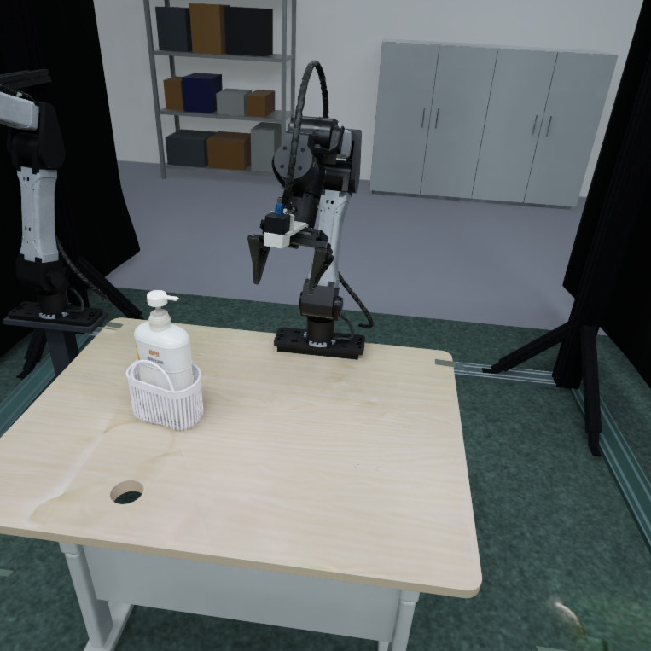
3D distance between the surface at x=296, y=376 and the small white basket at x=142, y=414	31.2 cm.
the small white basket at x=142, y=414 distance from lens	102.2 cm.
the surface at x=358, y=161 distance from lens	112.3 cm.
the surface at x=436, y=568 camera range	77.1 cm.
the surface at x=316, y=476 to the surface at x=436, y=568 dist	23.8 cm.
